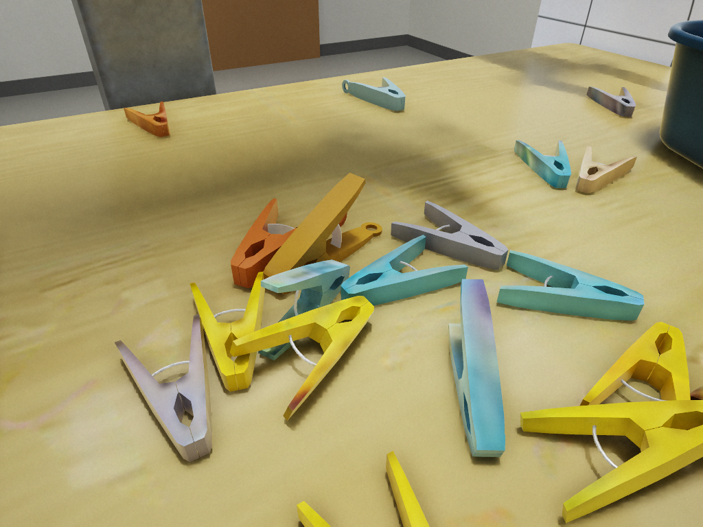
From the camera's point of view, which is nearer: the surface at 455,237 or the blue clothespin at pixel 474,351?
The blue clothespin at pixel 474,351

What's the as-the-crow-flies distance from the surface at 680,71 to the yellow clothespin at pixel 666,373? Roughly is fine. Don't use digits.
Twenty-three centimetres

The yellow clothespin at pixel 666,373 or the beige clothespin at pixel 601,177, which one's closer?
The yellow clothespin

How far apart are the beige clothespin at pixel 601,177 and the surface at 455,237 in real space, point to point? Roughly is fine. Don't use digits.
Twelve centimetres

